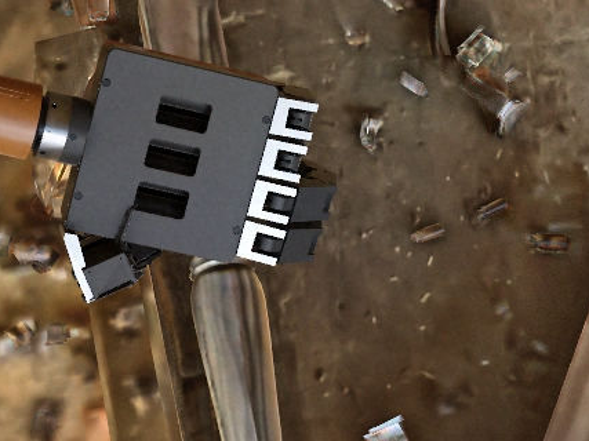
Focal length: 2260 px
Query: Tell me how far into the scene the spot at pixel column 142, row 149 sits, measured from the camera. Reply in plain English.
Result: It's 4.9 feet away.
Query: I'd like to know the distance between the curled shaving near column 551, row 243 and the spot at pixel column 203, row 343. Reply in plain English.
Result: Roughly 0.9 feet.
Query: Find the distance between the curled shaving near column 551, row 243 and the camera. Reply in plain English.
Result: Estimated at 5.6 feet.
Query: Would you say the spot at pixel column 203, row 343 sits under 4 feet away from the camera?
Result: no
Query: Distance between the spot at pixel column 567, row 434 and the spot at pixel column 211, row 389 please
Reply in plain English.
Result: That's roughly 0.8 feet.
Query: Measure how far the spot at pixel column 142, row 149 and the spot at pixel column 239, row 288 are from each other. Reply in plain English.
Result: About 0.6 feet.
